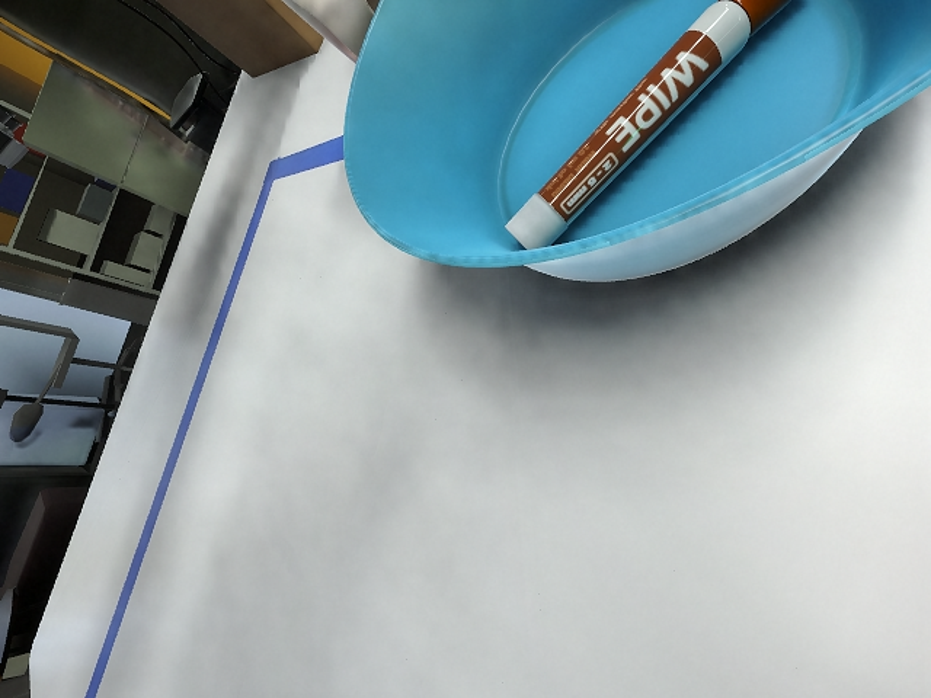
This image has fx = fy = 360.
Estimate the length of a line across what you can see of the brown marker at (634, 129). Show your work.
Physical span ≈ 1.6 cm
Opposite edges: (614, 109), (648, 142)
Span in the image = √((648 − 614)² + (142 − 109)²) = 47 px
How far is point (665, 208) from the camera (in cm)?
12.4
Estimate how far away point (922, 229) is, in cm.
8.8
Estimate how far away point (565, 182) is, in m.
0.129
